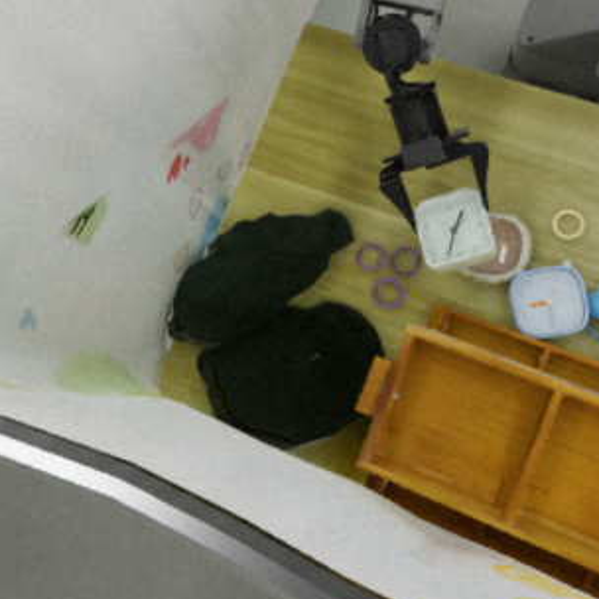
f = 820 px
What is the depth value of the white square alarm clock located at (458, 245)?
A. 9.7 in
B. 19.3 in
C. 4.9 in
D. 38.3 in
D
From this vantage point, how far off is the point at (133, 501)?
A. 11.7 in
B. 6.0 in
A
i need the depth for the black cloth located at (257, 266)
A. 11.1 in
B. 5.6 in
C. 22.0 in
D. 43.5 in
D
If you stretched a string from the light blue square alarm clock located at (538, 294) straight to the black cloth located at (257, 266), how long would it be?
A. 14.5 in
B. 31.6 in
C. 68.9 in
A
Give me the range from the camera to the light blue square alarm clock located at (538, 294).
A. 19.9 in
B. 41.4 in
B
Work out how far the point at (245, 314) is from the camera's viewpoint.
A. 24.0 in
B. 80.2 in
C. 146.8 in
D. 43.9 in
D
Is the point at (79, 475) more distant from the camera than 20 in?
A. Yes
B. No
B
